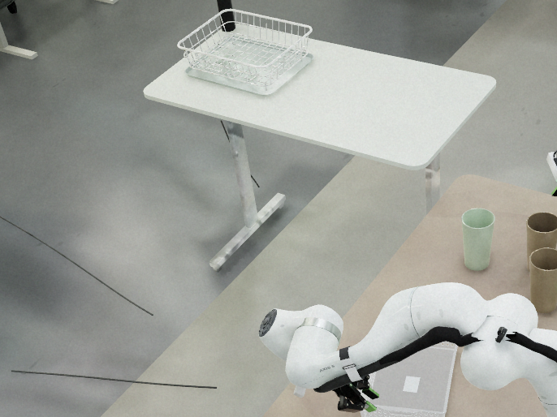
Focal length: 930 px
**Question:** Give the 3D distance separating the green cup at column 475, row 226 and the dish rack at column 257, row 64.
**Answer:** 1.39 m

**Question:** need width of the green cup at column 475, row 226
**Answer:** 0.08 m

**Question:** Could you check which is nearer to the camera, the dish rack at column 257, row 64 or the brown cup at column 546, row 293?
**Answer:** the brown cup

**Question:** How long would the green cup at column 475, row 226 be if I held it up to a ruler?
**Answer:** 0.17 m

